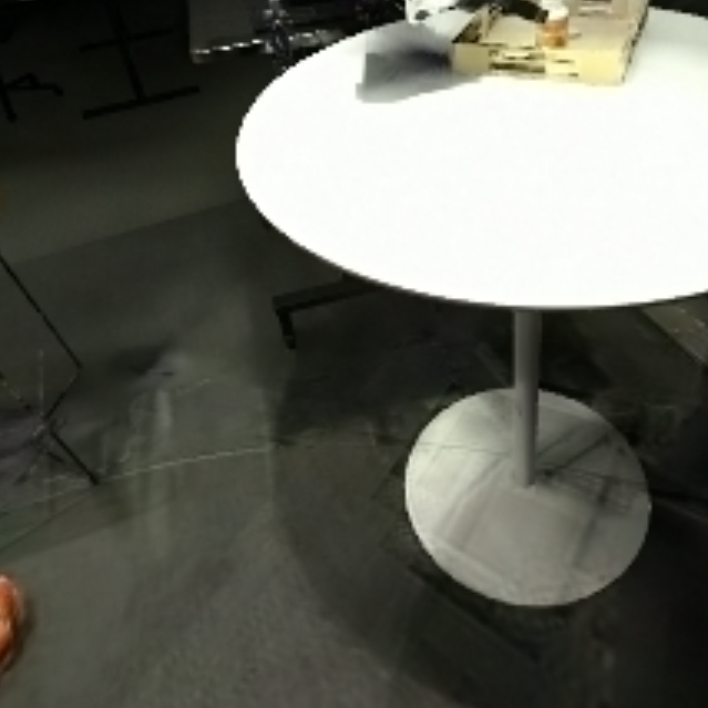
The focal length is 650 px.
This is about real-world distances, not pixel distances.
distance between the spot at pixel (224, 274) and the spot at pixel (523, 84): 168 centimetres
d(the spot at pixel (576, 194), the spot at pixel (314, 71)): 58 centimetres
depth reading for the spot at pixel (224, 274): 246 centimetres
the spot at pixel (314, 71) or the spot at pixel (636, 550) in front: the spot at pixel (314, 71)
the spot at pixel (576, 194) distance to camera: 75 centimetres
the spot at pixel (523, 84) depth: 96 centimetres
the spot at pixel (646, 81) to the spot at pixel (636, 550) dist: 106 centimetres
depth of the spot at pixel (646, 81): 92 centimetres
